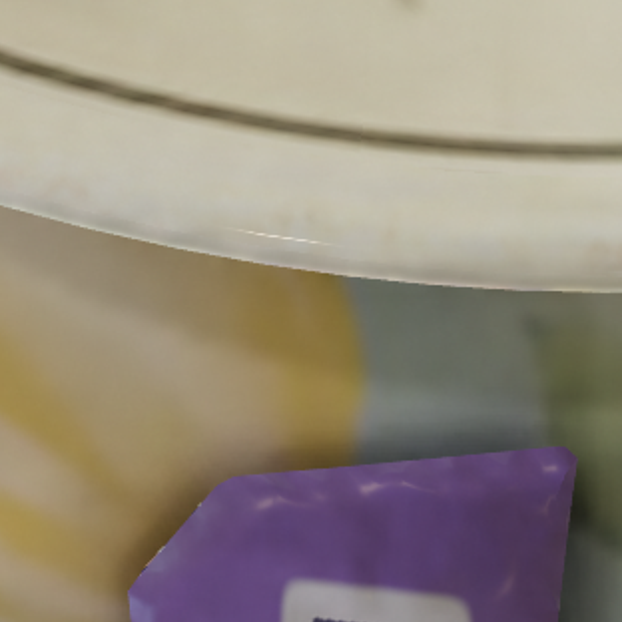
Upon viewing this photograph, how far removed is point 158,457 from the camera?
189mm

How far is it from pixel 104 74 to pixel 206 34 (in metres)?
0.012

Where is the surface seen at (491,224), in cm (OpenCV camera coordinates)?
(1.3, -0.6, 11.1)

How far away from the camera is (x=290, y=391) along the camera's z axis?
188 millimetres

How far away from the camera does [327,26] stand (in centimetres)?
12.8

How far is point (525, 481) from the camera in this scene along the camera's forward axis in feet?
0.597

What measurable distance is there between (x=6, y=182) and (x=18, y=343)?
0.258 ft

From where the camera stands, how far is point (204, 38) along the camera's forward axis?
12.4 cm

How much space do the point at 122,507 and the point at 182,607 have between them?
15 millimetres

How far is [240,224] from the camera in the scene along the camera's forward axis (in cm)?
11.1

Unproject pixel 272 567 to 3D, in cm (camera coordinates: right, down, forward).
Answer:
(-0.5, 3.1, 18.3)

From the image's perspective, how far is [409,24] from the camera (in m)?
0.129

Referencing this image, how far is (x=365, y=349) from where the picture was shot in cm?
18.7

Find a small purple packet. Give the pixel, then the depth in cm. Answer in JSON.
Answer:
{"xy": [427, 587], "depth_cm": 18.2}
